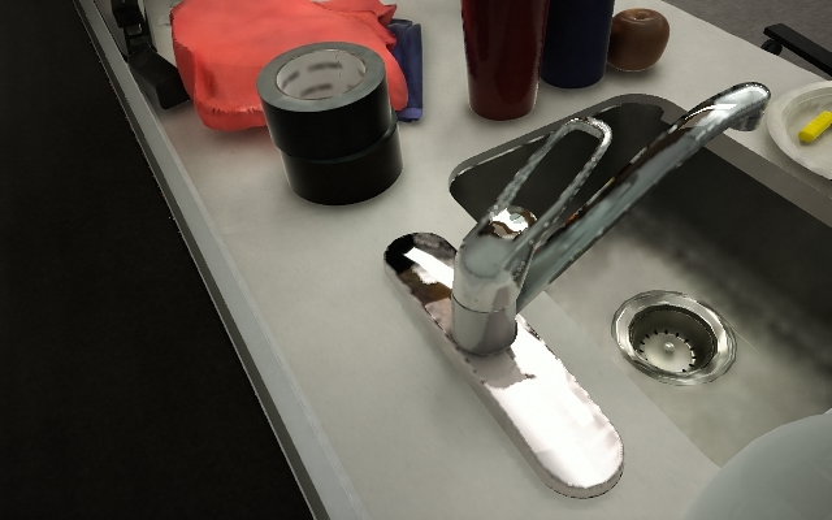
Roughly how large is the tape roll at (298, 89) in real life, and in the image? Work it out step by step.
Real size ~ 10.8 cm
Opposite edges: (262, 111), (388, 90)
Size in pixels = sqrt((388 - 262)**2 + (111 - 90)**2) = 128 px
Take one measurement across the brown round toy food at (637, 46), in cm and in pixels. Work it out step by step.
Real size ~ 6.6 cm
Opposite edges: (634, 71), (643, 7)
Size in pixels = sqrt((643 - 634)**2 + (71 - 7)**2) = 65 px
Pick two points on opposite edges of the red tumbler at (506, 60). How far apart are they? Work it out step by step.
Real size ~ 7.5 cm
Opposite edges: (465, 60), (542, 60)
Size in pixels = 542 - 465 = 77 px
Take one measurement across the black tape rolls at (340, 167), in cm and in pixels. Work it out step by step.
Real size ~ 10.9 cm
Opposite edges: (291, 187), (400, 144)
Size in pixels = sqrt((400 - 291)**2 + (187 - 144)**2) = 117 px
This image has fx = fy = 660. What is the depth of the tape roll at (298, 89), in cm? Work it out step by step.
Distance from the camera = focal length * real size / size in pixels = 660 * 10.8 / 128 = 55.7 cm
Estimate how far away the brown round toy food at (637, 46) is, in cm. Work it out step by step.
Distance from the camera = focal length * real size / size in pixels = 660 * 6.6 / 65 = 67.0 cm
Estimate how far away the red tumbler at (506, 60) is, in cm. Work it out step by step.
Distance from the camera = focal length * real size / size in pixels = 660 * 7.5 / 77 = 64.3 cm
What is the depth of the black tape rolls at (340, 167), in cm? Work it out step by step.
Distance from the camera = focal length * real size / size in pixels = 660 * 10.9 / 117 = 61.5 cm
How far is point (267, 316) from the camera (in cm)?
51.6
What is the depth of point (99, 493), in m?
1.362
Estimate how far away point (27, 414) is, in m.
1.513
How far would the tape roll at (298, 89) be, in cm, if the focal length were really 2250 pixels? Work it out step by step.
Distance from the camera = focal length * real size / size in pixels = 2250 * 10.8 / 128 = 189.8 cm
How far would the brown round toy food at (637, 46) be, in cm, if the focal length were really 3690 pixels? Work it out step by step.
Distance from the camera = focal length * real size / size in pixels = 3690 * 6.6 / 65 = 374.7 cm
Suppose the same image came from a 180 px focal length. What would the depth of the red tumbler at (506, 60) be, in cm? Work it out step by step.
Distance from the camera = focal length * real size / size in pixels = 180 * 7.5 / 77 = 17.5 cm
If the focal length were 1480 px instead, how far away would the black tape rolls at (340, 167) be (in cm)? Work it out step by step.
Distance from the camera = focal length * real size / size in pixels = 1480 * 10.9 / 117 = 137.9 cm
